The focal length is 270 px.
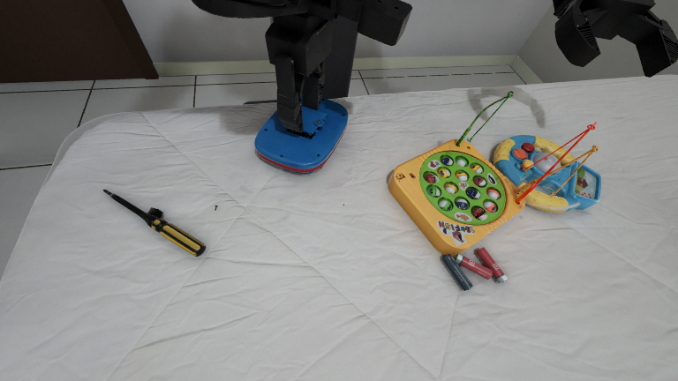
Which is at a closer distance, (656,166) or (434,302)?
(434,302)

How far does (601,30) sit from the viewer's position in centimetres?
39.1

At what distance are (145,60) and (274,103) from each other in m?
1.242

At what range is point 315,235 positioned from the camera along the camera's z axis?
0.384m

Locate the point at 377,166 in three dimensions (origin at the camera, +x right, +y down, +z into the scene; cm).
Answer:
(6.6, -4.2, 46.5)

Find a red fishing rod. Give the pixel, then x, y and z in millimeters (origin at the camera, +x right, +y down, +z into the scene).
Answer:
(520, 198), at (272, 13, 406)

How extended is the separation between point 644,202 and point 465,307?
422mm

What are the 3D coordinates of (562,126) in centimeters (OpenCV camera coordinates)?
(47.7, -13.7, 57.7)

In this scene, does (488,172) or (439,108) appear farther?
(439,108)

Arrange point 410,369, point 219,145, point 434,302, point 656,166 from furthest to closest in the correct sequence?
point 656,166, point 219,145, point 434,302, point 410,369

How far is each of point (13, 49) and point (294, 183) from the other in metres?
1.671

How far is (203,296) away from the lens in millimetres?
326

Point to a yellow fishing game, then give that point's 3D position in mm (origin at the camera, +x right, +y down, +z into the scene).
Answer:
(463, 226), at (175, 51, 383)

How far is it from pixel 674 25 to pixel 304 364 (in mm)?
1921

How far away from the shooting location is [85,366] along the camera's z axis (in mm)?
280

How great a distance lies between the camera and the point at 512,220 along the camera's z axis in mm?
433

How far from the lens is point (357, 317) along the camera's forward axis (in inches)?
13.11

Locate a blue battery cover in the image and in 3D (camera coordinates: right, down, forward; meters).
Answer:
(312, 118), at (-0.045, -0.119, 0.448)

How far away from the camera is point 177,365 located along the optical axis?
11.34 inches

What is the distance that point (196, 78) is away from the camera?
58.54 inches

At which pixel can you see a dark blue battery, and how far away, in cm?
(457, 271), 36.3 cm
